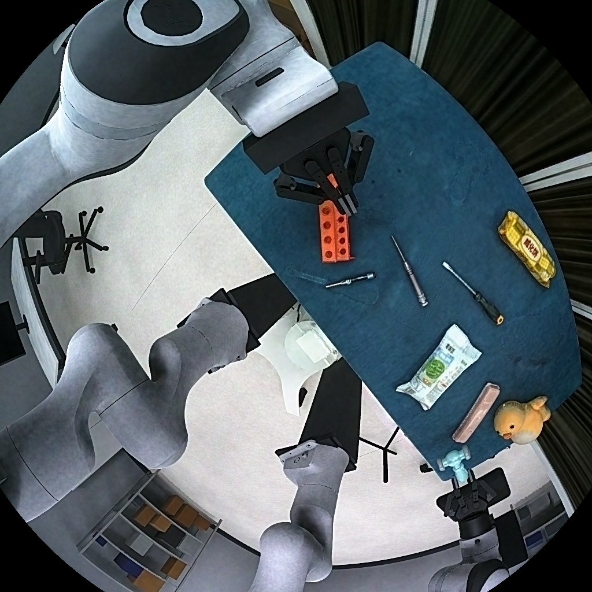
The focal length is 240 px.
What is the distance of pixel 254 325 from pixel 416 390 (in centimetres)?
42.3

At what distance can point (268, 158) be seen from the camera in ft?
0.494

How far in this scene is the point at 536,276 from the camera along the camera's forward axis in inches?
13.95

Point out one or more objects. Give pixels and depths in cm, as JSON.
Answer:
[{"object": "black screwdriver", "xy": [477, 296], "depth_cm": 41.6}, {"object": "yellow biscuit pack", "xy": [526, 240], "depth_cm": 33.7}, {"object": "light blue toy hammer", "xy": [461, 476], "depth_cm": 35.4}, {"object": "white snack bag", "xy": [451, 351], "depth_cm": 44.8}, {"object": "pink long case", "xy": [485, 403], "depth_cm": 44.9}, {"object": "yellow plush toy", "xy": [515, 427], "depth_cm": 37.7}]

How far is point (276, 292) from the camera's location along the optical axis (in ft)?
2.671

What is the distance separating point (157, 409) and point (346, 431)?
1.951 feet

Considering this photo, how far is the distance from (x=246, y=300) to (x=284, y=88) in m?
0.553

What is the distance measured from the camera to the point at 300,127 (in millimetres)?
136

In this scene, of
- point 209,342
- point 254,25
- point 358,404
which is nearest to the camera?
point 254,25

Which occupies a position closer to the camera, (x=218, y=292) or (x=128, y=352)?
(x=128, y=352)

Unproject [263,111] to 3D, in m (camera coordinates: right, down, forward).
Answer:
(-0.019, -0.110, 0.114)

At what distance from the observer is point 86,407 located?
19.9 cm

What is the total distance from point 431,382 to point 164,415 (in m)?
0.520

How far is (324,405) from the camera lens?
2.679ft

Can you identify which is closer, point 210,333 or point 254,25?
point 254,25

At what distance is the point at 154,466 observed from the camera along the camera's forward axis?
0.808 feet

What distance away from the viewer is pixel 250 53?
0.344 ft

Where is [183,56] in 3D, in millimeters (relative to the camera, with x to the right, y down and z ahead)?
(-51, -108, 62)
